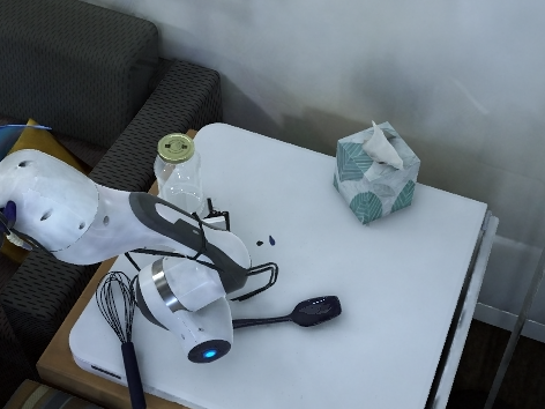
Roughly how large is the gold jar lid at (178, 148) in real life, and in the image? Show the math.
Physical span ≈ 6.6 cm
Opposite edges: (157, 148), (194, 148)
Span in pixels = 194 − 157 = 37 px
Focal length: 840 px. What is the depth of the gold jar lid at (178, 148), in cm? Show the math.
Distance from the camera = focal length × physical span ÷ span in pixels = 840 × 6.6 ÷ 37 = 149.8 cm
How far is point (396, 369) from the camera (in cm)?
141.8
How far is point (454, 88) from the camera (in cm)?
172.8
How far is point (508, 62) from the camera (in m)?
1.63
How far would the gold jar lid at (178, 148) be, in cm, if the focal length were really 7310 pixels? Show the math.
Distance from the camera = focal length × physical span ÷ span in pixels = 7310 × 6.6 ÷ 37 = 1303.9 cm
